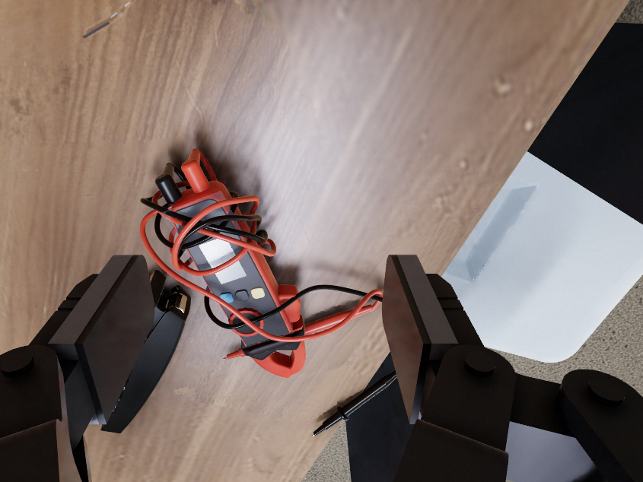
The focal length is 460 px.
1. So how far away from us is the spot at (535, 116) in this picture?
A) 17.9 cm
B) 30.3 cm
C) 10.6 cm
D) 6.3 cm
B
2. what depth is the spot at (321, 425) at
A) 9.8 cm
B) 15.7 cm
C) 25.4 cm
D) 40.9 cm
D
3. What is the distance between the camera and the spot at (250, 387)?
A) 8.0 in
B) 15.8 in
B
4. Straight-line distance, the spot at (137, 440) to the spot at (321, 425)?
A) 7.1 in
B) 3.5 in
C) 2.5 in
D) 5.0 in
A
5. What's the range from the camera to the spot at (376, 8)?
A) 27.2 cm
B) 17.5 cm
A
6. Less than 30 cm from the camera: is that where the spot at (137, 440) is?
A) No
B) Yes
A
